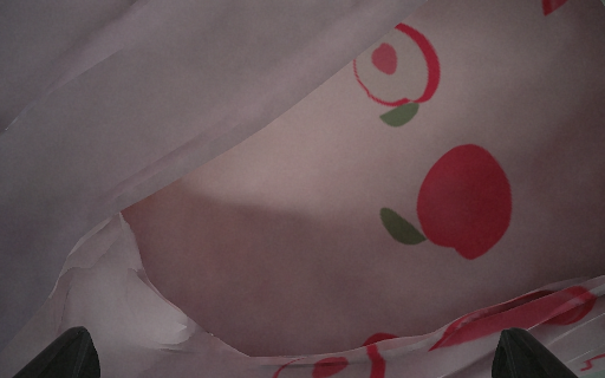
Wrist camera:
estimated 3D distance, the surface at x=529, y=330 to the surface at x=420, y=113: 4 in.
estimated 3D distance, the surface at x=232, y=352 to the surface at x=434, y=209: 4 in.
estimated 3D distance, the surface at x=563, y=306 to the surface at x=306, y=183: 4 in.
